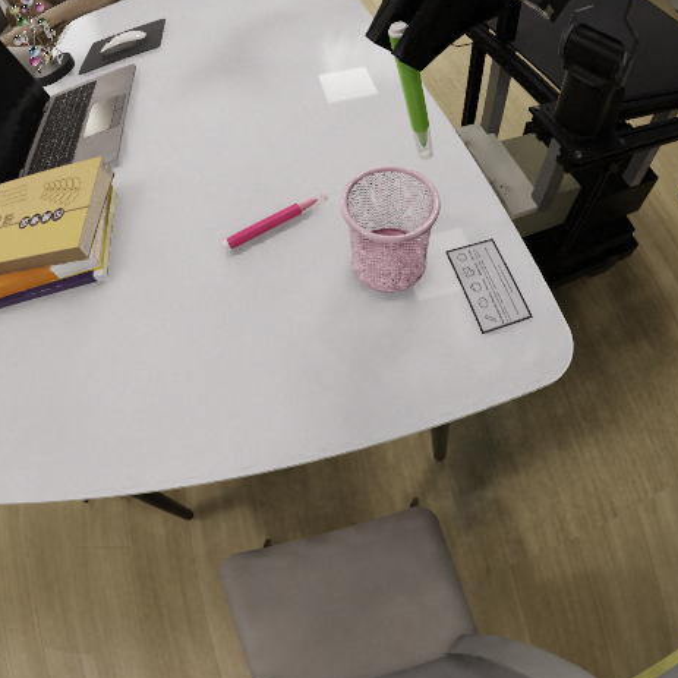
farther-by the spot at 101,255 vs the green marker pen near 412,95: 20.6 cm
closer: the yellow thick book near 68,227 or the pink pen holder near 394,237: the pink pen holder
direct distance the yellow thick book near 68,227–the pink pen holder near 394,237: 37.6 cm
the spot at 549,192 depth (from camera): 90.3 cm
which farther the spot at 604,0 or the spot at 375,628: the spot at 375,628
